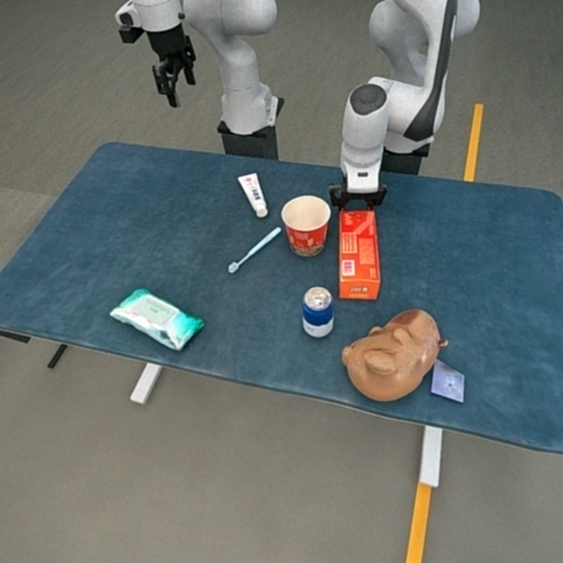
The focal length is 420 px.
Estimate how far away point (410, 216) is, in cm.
109.8
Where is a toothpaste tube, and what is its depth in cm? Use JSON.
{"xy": [253, 185], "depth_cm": 118.3}
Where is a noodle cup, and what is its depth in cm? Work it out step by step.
Location: (311, 226)
Edge pixels: (301, 196), (318, 253)
Span in the image = √((318 - 301)² + (253 - 196)²) = 59 px
Physical span ≈ 14.7 cm
Depth = focal length × physical span / span in the image = 420 × 14.7 / 59 = 104.6 cm
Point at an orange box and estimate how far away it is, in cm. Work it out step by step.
Location: (351, 235)
Edge pixels: (339, 254), (378, 254)
Span in the image = 378 - 339 = 39 px
Physical span ≈ 8.9 cm
Depth = focal length × physical span / span in the image = 420 × 8.9 / 39 = 95.8 cm
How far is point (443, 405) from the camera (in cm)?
80.5
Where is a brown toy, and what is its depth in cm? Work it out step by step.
Location: (416, 347)
Edge pixels: (359, 390), (436, 355)
Span in the image = √((436 - 359)² + (390 - 355)²) = 85 px
Physical span ≈ 16.5 cm
Depth = focal length × physical span / span in the image = 420 × 16.5 / 85 = 81.5 cm
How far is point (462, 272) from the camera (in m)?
0.984
